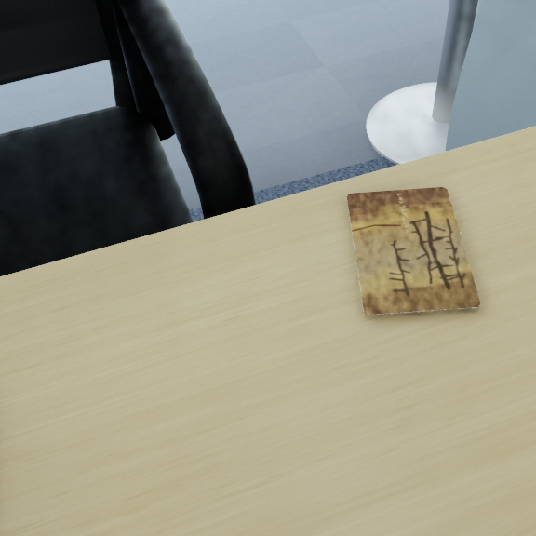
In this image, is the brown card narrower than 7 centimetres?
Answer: Yes.
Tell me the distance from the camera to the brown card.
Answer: 37.4 centimetres.
